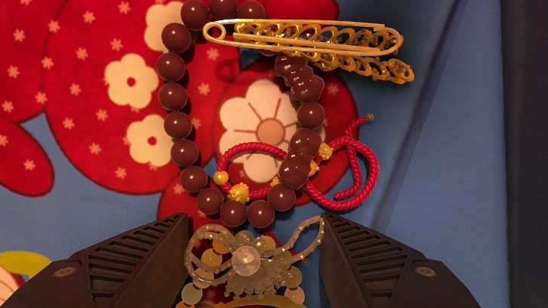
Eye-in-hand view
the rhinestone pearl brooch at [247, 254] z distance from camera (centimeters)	12.1
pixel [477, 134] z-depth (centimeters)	14.0
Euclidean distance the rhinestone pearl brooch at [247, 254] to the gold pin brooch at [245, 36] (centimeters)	8.0
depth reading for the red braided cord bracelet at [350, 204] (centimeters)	13.5
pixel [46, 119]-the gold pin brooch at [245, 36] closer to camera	gold pin brooch at [245, 36]
